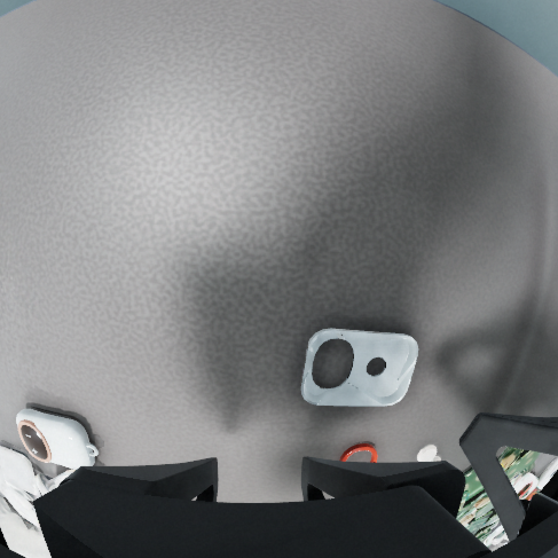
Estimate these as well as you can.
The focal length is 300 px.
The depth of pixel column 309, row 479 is 9.1cm.
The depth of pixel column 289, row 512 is 3.6cm.
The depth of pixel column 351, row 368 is 12.9cm.
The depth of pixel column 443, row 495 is 4.2cm.
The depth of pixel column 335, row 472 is 6.8cm.
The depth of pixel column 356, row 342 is 12.5cm.
